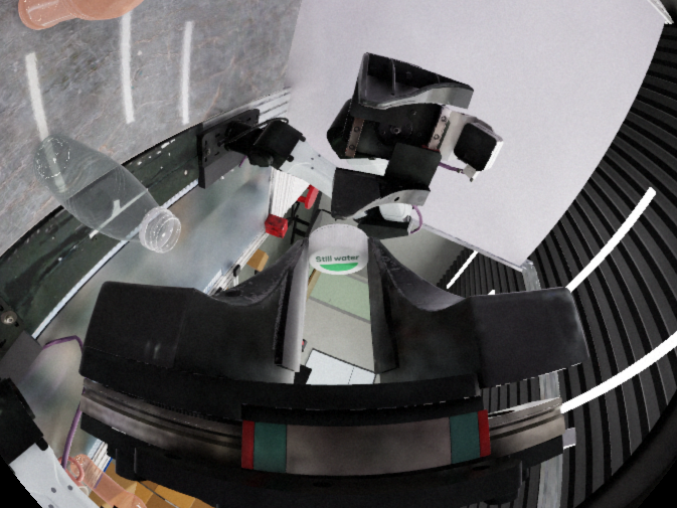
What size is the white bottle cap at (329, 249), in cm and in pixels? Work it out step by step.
True size ≈ 2.9 cm
Edges: (309, 249), (367, 249)
Size in pixels = 367 - 309 = 58 px
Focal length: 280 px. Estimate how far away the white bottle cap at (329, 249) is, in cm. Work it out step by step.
Distance = focal length × true size / size in pixels = 280 × 2.9 / 58 = 14.0 cm
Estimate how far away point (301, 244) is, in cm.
13.7
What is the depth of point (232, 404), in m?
0.026
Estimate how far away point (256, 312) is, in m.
0.063
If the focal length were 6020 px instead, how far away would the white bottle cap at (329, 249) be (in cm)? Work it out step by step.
Distance = focal length × true size / size in pixels = 6020 × 2.9 / 58 = 301.0 cm
